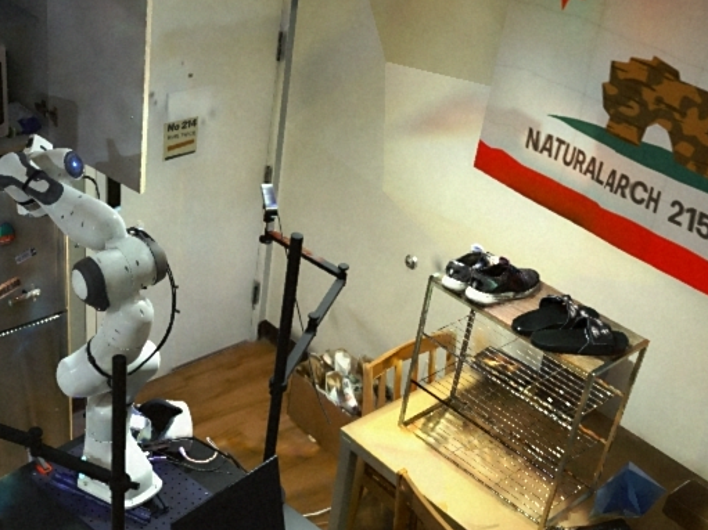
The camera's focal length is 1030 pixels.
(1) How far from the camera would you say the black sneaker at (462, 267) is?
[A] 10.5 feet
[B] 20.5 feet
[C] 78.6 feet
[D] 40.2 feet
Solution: A
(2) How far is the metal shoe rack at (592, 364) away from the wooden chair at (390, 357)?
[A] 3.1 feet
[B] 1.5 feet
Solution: A
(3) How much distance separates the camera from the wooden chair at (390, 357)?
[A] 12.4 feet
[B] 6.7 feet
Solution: A
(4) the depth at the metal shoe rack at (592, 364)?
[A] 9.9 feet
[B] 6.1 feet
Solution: A
